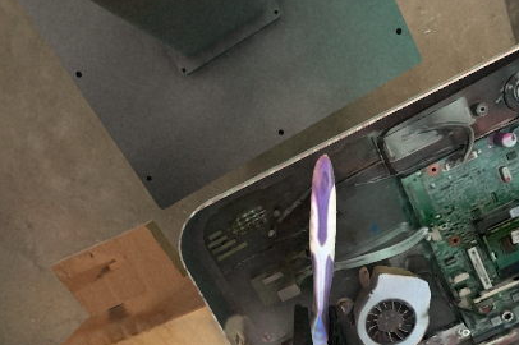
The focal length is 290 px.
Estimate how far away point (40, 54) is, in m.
0.87
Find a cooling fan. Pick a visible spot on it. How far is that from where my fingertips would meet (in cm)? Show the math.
Where the fingertips would meet: at (317, 323), depth ≈ 15.6 cm
Cooling fan: at (375, 312), depth ≈ 18.7 cm
Ahead = object depth - fingertip depth = 18.7 - 15.6 = 3.1 cm
Right of the fingertips ≈ 4.1 cm
Down from the fingertips ≈ 0.9 cm
Straight-line distance = √(ahead² + right² + down²) = √(3.1² + 4.1² + 0.9²) = 5.2 cm
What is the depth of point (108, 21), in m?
0.46
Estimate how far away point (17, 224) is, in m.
0.98
